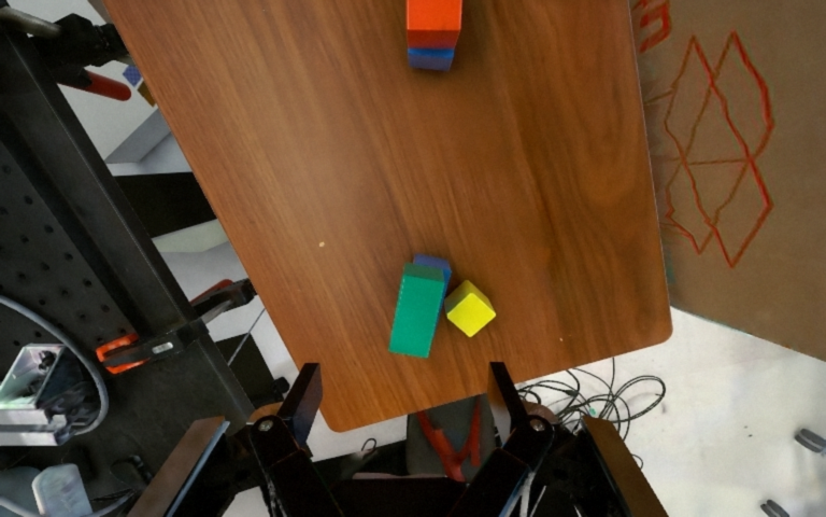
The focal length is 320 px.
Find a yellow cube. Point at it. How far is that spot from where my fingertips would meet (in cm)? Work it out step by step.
Where the fingertips would meet: pixel (404, 362), depth ≈ 17.5 cm
Yellow cube: pixel (458, 307), depth ≈ 24.7 cm
Ahead = object depth - fingertip depth = 24.7 - 17.5 = 7.2 cm
Right of the fingertips ≈ 4.0 cm
Down from the fingertips ≈ -1.9 cm
Straight-line distance = sqrt(ahead^2 + right^2 + down^2) = sqrt(7.2^2 + 4.0^2 + (-1.9)^2) = 8.5 cm
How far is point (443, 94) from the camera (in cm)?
23.2
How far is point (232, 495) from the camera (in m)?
0.116
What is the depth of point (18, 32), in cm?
24.3
